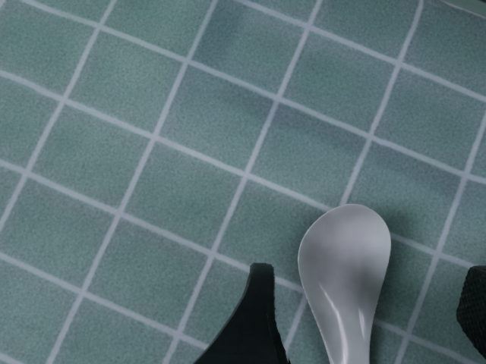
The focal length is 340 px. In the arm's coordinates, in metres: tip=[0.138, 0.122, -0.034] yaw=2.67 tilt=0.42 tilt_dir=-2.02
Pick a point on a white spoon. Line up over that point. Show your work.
White spoon: pixel (348, 271)
Going straight down, the gripper lands at: (335, 270)
Error right in the image ≈ 0.006 m
Error up in the image ≈ 0.000 m
Image right, in the arm's axes = (cos(yaw), sin(yaw)) = (cos(2.67), sin(2.67)) = (-0.891, 0.454)
Image up, in the arm's axes = (-sin(yaw), cos(yaw)) = (-0.454, -0.891)
Move = error right * image right + error up * image up = 0.006 * (-0.891, 0.454) + 0.000 * (-0.454, -0.891) = (-0.005, 0.003) m
New position = tip + move = (0.138, 0.122) + (-0.005, 0.003) = (0.133, 0.125) m
Length of the move = sqrt((-0.005)^2 + 0.003^2) = 0.006 m
Lined up already (within 0.02 m)? 0.006 < 0.02, so yes
